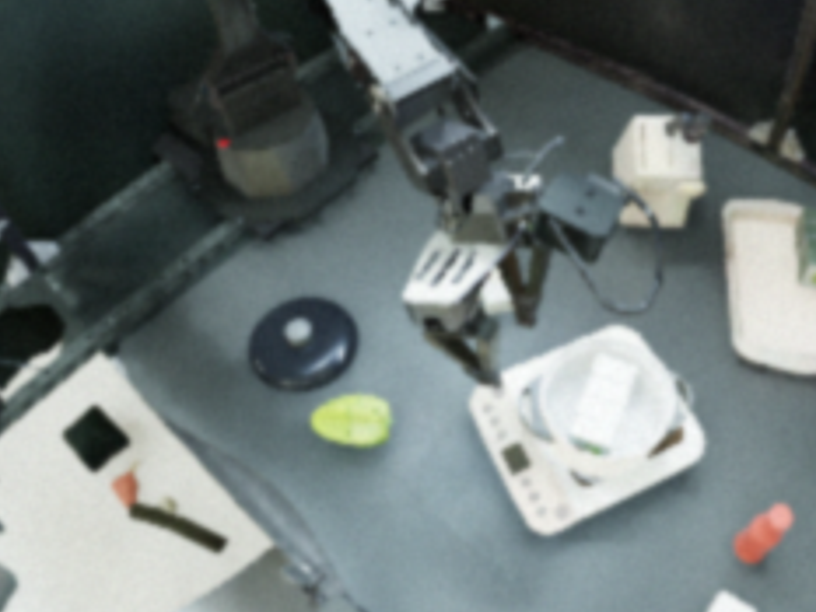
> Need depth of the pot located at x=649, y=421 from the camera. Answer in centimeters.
59.1 cm
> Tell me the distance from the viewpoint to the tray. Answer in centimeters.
64.8 cm
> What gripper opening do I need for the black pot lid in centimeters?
11.2 cm
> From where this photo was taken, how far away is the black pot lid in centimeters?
72.7 cm
